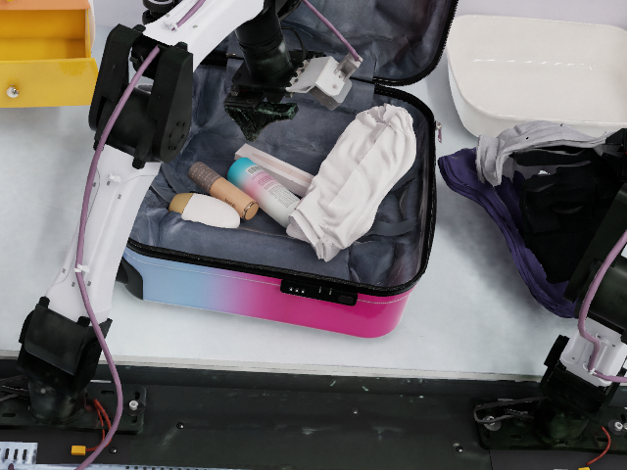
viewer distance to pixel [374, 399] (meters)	1.3
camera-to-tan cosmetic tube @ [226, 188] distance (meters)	1.5
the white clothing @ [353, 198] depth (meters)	1.4
